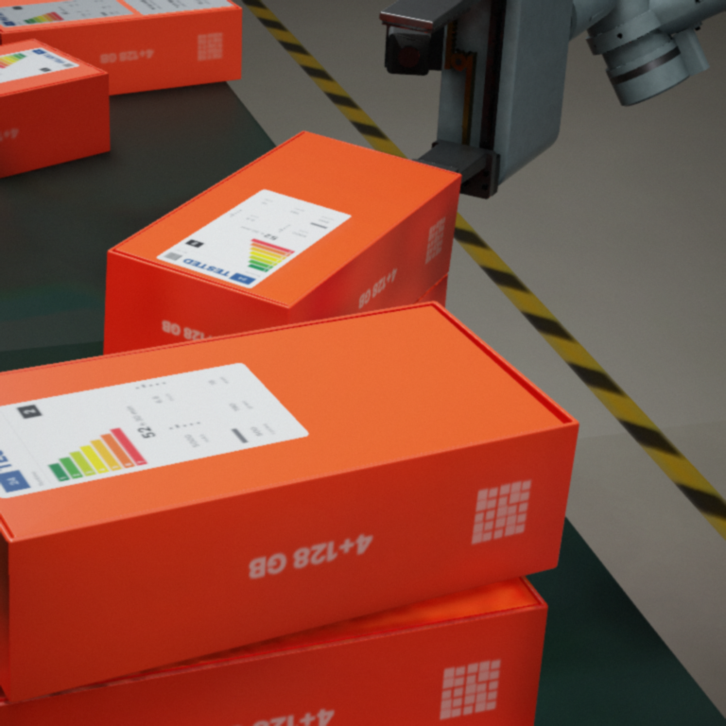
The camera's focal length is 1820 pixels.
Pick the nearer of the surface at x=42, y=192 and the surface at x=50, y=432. surface at x=50, y=432
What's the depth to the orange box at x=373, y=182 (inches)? 34.6
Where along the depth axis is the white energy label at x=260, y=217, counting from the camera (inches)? 32.6
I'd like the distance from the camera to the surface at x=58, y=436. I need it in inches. 20.8
